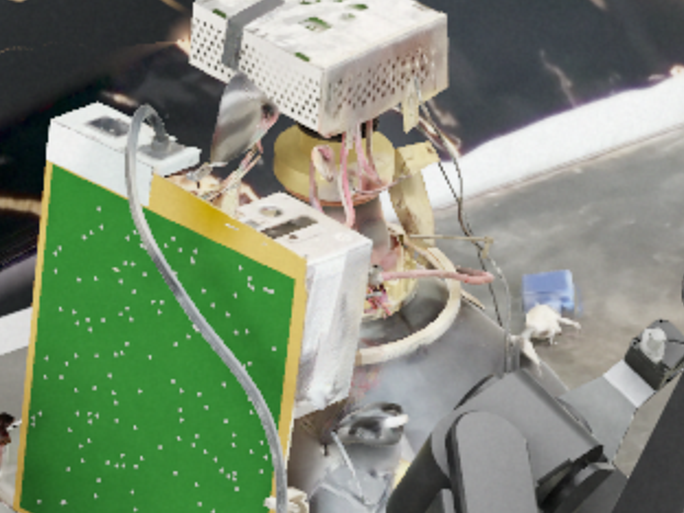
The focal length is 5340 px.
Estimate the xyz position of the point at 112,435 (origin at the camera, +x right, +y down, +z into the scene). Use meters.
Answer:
(-0.130, 0.102, 3.033)

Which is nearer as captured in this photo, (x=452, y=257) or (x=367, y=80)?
(x=367, y=80)

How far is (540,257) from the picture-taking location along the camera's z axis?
3.530 metres

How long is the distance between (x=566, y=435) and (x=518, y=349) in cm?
37.2

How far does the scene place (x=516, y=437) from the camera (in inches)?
105.05

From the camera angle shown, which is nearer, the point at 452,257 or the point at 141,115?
the point at 141,115

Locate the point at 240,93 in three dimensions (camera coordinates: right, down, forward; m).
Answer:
(-0.057, -0.091, 2.984)

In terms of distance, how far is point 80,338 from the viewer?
3035 millimetres

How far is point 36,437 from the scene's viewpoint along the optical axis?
307.9cm

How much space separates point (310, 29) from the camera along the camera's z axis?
2.991m

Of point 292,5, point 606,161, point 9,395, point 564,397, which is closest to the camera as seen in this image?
point 564,397

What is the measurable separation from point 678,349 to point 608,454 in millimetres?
66

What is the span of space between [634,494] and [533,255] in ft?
3.382

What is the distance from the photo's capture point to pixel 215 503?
2.984m

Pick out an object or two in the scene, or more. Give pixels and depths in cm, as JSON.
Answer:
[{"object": "blue block", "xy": [542, 299], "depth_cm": 344.8}]

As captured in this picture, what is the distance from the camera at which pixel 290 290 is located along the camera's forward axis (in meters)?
2.907

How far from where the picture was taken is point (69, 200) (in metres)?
3.018

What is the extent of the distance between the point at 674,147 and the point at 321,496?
0.762m
